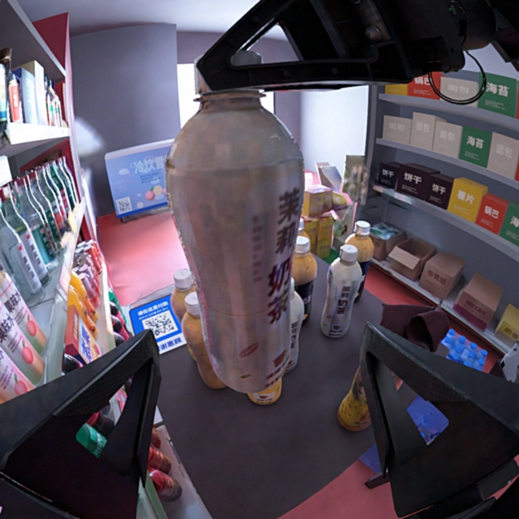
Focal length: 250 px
What's the distance from my viewpoint to the pale milk tea bottle seen at (238, 153)? Use a full sentence.
Answer: The distance from the camera to the pale milk tea bottle seen at (238, 153) is 9 centimeters.
What's the distance from my viewpoint to the point at (259, 123)? Use a full sentence.
Answer: The distance from the camera to the point at (259, 123) is 9 centimeters.
What's the distance from my viewpoint to the point at (222, 175)? Use a full sentence.
Answer: The distance from the camera to the point at (222, 175) is 9 centimeters.
